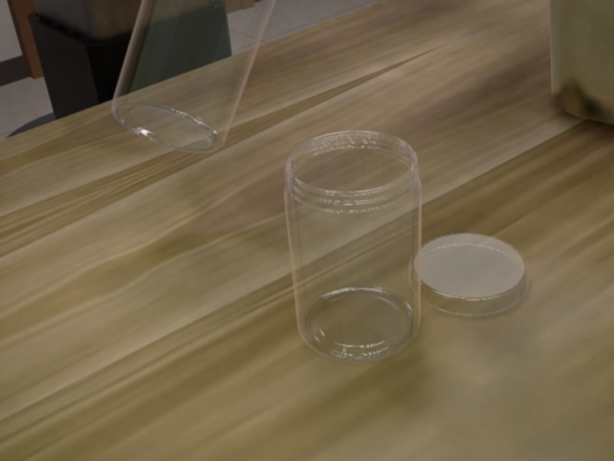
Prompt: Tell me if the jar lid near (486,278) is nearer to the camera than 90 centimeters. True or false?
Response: true

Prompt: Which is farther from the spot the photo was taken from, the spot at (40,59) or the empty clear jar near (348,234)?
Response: the spot at (40,59)

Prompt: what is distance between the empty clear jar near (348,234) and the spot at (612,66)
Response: 32.9 centimeters

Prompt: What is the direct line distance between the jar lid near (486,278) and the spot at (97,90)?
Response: 48.6 centimeters

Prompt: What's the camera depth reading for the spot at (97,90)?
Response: 78.8 centimeters

